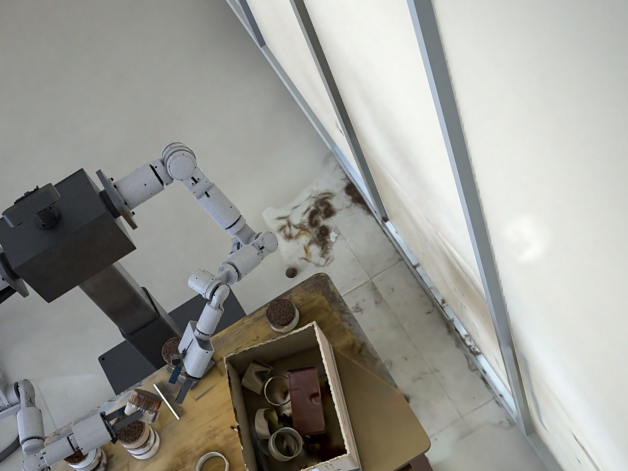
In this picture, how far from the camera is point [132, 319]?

3.80 m or so.

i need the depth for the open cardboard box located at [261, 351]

3.54 m from the camera.

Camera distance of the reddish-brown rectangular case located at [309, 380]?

That's 3.48 m.

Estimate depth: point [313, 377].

That's 3.48 m.

